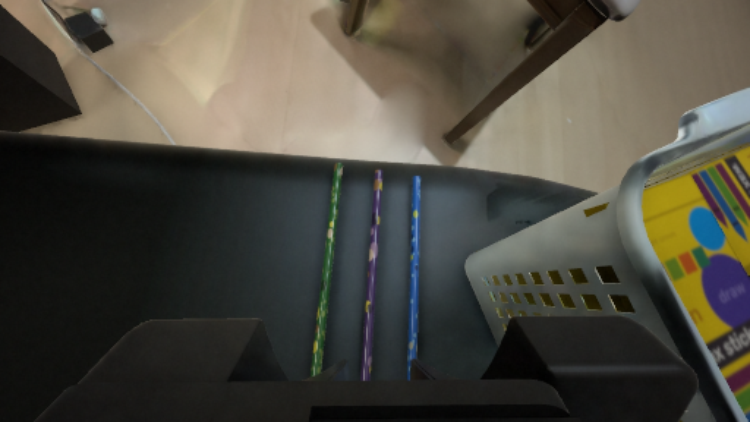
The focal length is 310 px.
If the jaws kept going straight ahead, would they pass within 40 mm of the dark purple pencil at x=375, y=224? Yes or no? Yes.
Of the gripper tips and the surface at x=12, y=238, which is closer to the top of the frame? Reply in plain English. The surface at x=12, y=238 is closer to the top edge than the gripper tips.
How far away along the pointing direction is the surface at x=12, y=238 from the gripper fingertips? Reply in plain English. Around 71 mm forward.
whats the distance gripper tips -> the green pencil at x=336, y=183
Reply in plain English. It's 146 mm.
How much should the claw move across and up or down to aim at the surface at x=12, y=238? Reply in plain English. Move 236 mm to the left and 32 mm up.
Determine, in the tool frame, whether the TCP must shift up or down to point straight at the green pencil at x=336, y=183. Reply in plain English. For pointing at the green pencil at x=336, y=183, the required vertical shift in the end effector's frame is up.
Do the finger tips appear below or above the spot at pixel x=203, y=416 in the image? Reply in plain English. The finger tips appear above the spot at pixel x=203, y=416 in the image.
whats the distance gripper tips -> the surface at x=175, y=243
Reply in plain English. roughly 171 mm
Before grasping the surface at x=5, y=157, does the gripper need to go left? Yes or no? Yes.
